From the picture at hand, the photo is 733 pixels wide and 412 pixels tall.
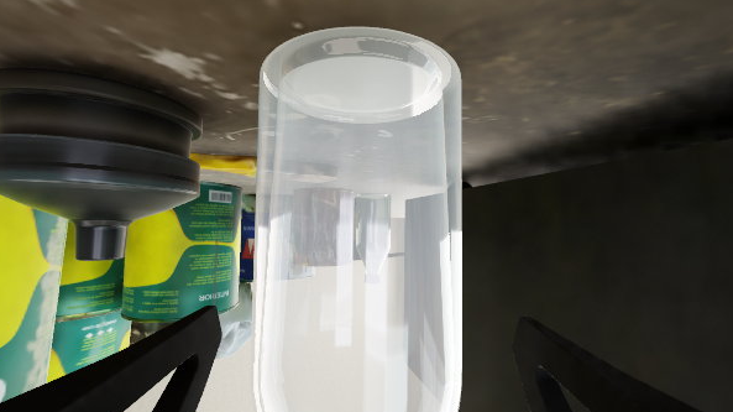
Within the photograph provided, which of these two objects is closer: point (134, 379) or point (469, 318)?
point (134, 379)

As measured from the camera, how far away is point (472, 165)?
32.0 cm

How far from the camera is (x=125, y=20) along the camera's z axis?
0.097 m

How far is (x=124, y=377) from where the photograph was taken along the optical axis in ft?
0.217

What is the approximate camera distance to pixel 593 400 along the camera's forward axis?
0.232ft

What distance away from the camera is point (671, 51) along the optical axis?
4.37 inches

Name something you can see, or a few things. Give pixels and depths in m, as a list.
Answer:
- clear bottle (343, 366): 0.075 m

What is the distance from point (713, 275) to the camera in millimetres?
120

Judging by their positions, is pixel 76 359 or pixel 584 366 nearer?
pixel 584 366

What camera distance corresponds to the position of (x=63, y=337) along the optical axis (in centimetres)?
45.4

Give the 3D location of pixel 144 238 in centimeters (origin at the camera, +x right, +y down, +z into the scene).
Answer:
(-31.9, 4.6, 45.2)

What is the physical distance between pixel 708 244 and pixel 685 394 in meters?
0.060

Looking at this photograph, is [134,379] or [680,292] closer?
[134,379]

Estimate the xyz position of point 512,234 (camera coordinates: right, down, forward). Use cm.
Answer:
(10.2, 2.0, 22.3)

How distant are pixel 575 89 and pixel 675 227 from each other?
0.230ft

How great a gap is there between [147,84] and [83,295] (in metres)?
0.484

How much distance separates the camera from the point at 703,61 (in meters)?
0.117

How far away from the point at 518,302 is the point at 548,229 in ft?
0.183
